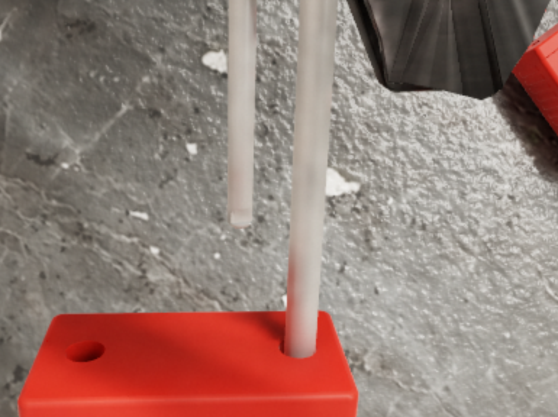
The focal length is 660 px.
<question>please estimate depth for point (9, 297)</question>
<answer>about 19.6 centimeters</answer>
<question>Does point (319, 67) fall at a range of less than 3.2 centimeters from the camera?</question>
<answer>no</answer>
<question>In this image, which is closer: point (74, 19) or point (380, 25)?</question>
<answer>point (380, 25)</answer>
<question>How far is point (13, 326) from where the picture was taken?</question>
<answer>about 19.7 centimeters</answer>
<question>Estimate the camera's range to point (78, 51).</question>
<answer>about 19.5 centimeters</answer>
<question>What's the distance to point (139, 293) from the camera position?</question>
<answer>about 20.0 centimeters</answer>
